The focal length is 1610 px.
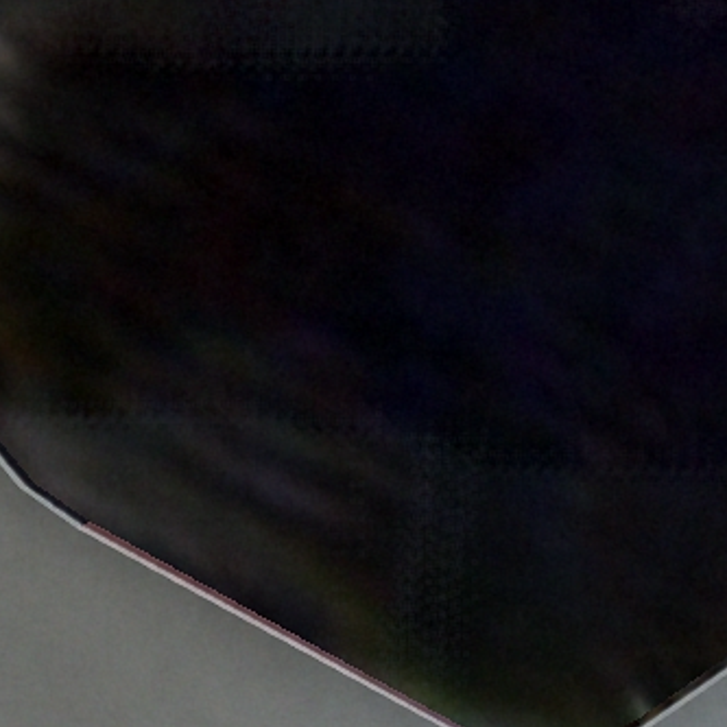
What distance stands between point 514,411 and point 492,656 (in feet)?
0.04

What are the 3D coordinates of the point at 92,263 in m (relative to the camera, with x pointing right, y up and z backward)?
(-0.011, 0.004, -0.068)

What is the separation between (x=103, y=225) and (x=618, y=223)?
0.02 metres

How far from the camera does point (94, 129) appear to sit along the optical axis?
6.6 cm

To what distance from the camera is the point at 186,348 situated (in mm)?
69

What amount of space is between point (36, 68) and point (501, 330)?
0.02 meters

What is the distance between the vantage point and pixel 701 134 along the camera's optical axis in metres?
0.06

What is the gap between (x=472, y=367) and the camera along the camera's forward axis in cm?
6.8

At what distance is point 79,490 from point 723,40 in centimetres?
3.3

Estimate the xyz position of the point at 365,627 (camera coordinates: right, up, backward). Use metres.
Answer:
(0.000, -0.012, -0.072)

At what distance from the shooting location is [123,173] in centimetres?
6.7

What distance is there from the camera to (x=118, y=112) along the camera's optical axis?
66 mm

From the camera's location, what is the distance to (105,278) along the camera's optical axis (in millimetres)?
68

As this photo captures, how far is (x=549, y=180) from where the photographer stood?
0.212ft

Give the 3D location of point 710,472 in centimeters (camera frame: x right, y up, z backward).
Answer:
(1.5, -0.5, -6.8)

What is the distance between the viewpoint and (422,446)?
0.07 m
